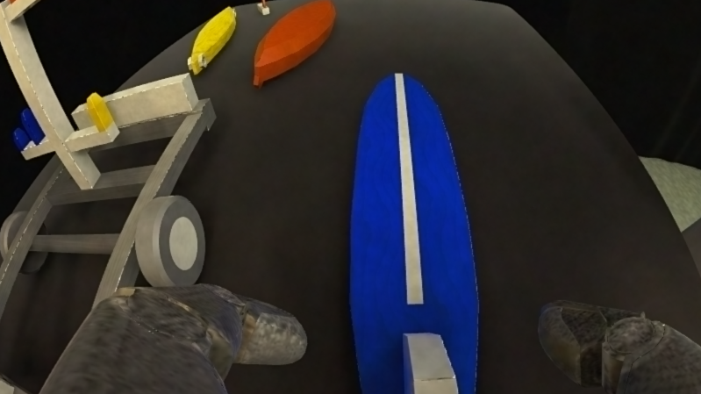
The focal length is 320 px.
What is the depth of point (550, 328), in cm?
6.9
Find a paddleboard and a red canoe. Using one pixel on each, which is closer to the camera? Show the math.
Paddleboard: pixel (411, 233), depth ~ 13.9 cm
Red canoe: pixel (273, 60), depth ~ 25.2 cm
Compare the depths: 13.9 < 25.2
Answer: paddleboard
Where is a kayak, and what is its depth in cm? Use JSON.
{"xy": [212, 42], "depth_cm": 31.0}
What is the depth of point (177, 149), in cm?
14.8
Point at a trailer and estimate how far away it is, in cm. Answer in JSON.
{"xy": [152, 247], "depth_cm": 10.2}
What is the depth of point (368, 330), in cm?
11.0
